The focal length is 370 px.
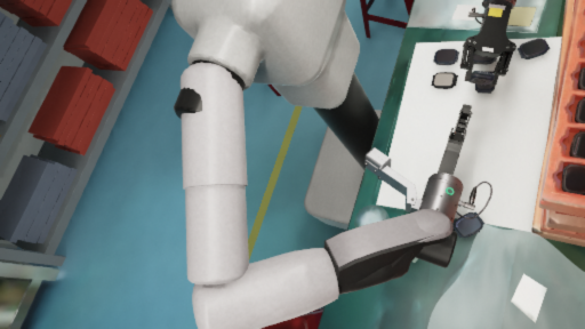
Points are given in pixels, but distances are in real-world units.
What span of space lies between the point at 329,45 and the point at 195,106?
0.922 feet

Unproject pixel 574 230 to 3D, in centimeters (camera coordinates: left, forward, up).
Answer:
(-48.6, 64.1, -11.3)

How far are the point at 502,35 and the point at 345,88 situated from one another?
0.308 m

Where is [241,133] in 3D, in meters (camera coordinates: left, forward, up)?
(0.072, 0.524, 0.044)

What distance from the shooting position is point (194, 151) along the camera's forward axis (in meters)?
0.494

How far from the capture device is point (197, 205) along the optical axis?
48.8 centimetres

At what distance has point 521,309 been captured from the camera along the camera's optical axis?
2.165ft

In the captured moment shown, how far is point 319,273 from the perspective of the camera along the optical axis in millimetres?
501

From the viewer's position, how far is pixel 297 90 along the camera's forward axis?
757 mm

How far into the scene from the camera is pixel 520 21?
0.879 meters

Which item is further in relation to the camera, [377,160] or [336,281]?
[377,160]

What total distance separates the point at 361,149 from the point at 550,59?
1.596 feet

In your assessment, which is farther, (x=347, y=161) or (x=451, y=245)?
(x=347, y=161)

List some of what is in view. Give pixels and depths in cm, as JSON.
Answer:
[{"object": "red stool", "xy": [363, 6], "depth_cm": 175.7}]

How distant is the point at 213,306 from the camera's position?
18.32 inches

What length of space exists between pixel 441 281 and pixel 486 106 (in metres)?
0.405

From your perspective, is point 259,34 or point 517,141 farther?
point 517,141

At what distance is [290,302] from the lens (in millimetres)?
482
